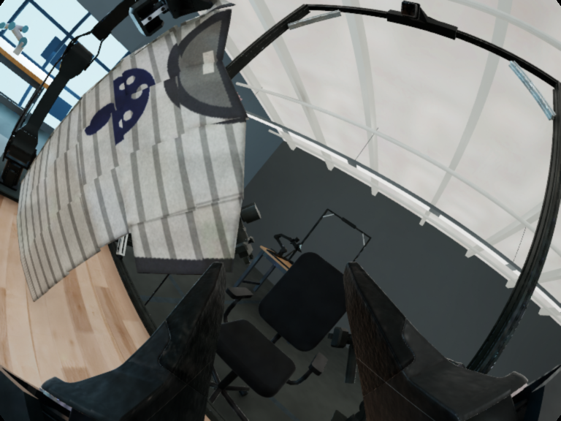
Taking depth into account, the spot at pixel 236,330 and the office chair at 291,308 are 37.6 centimetres apart.
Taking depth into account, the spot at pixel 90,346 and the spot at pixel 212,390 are 131.8 centimetres apart.
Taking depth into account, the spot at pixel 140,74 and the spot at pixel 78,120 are 10.8 centimetres apart.
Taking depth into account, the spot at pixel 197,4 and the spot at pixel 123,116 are 19.9 centimetres apart.
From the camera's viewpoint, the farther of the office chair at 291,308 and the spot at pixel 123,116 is the office chair at 291,308.
